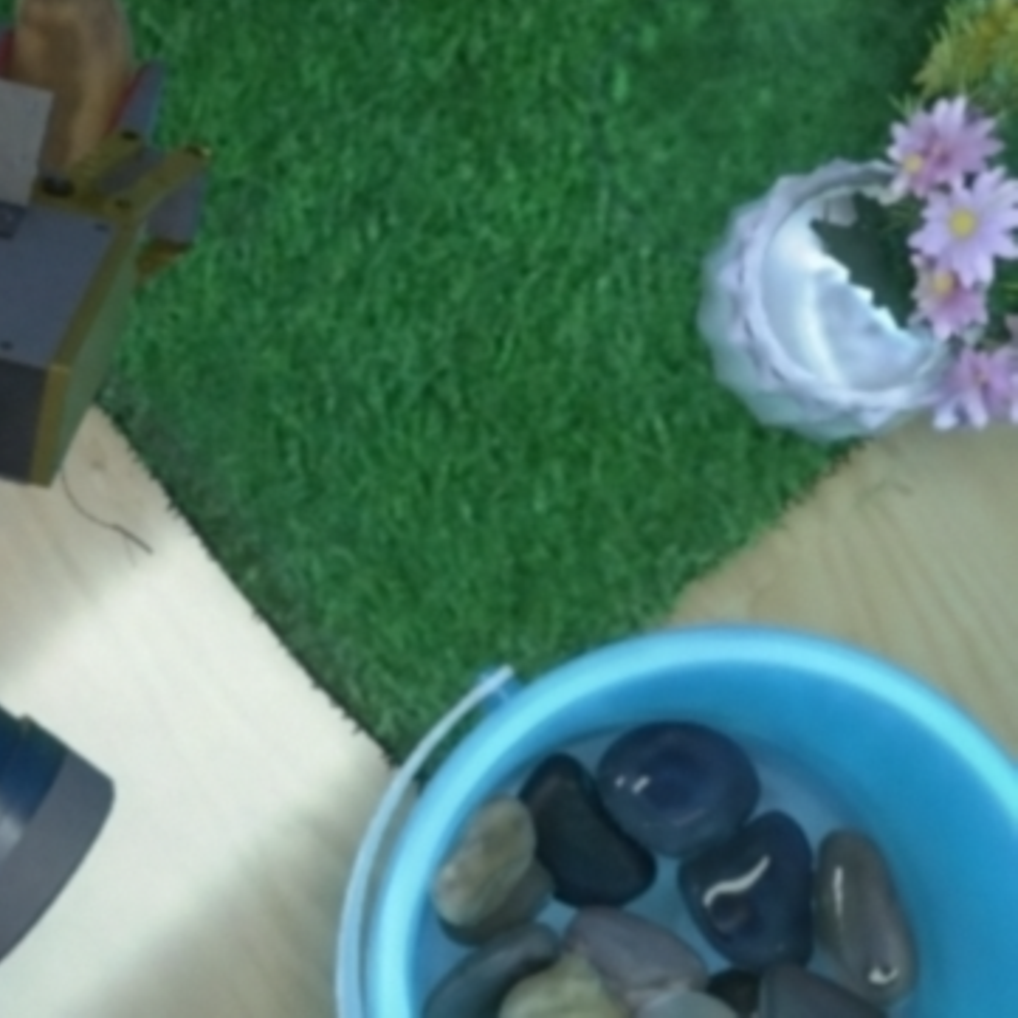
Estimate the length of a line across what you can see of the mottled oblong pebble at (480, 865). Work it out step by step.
Real size: about 4.4 cm
Edge pixels: (444, 915), (524, 806)
Size in the image = sqrt((524 - 444)^2 + (915 - 806)^2) = 135 px
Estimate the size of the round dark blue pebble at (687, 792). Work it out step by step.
Real size: about 4.8 cm
Edge pixels: (626, 732), (730, 835)
Size in the image = sqrt((730 - 626)^2 + (835 - 732)^2) = 146 px
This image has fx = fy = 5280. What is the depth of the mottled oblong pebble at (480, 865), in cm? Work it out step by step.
Distance from the camera = focal length * real size / size in the image = 5280 * 4.4 / 135 = 172.1 cm
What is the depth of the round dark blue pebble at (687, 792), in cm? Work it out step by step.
Distance from the camera = focal length * real size / size in the image = 5280 * 4.8 / 146 = 173.6 cm
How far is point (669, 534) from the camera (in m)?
1.759
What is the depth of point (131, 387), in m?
1.762
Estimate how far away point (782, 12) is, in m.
1.785
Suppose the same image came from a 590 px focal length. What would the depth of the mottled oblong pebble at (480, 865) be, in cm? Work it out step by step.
Distance from the camera = focal length * real size / size in the image = 590 * 4.4 / 135 = 19.2 cm
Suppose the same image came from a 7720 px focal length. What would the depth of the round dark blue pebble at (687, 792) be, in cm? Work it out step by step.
Distance from the camera = focal length * real size / size in the image = 7720 * 4.8 / 146 = 253.8 cm
